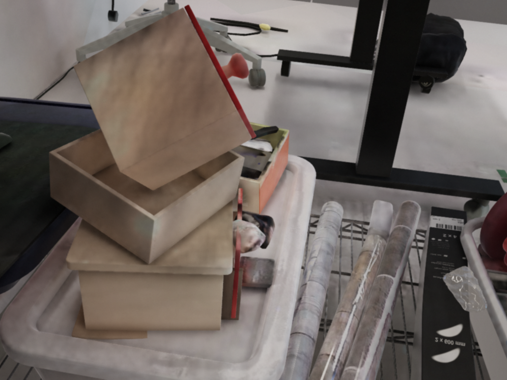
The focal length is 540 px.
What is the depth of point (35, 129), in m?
0.74
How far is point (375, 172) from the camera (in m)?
1.27
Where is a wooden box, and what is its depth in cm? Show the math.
Pixel: (156, 112)
Edge pixels: (102, 133), (244, 59)
Apparent size = √((244 − 102)² + (133 − 59)²) = 160 px
Real size ≈ 14.9 cm
Depth = focal length × real size / apparent size = 540 × 14.9 / 160 = 50.3 cm
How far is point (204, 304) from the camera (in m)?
0.54
